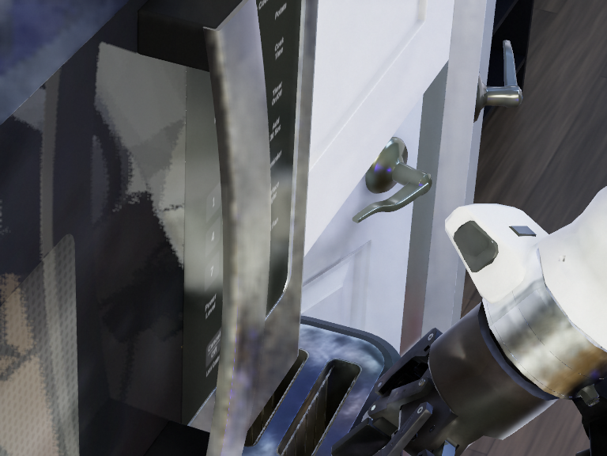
Measured from the camera, the farther of point (x=106, y=290) and point (x=587, y=432) is point (x=587, y=432).
The distance between the lens and point (x=128, y=355) is eight hundred eighty-three millimetres.
Point (x=574, y=339) is at a depth of one thousand one hundred ninety millimetres.
The depth at point (x=454, y=62) is two thousand two hundred sixty-nine millimetres.
